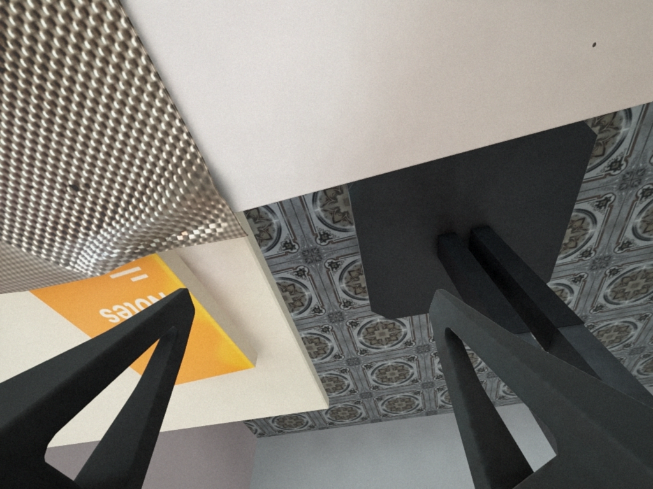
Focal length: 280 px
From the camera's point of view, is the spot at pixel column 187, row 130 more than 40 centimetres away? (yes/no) no
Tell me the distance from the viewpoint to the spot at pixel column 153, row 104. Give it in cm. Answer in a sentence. It's 15.3 centimetres away.
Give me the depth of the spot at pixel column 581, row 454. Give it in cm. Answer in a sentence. The spot at pixel column 581, row 454 sits about 5.3 centimetres away.
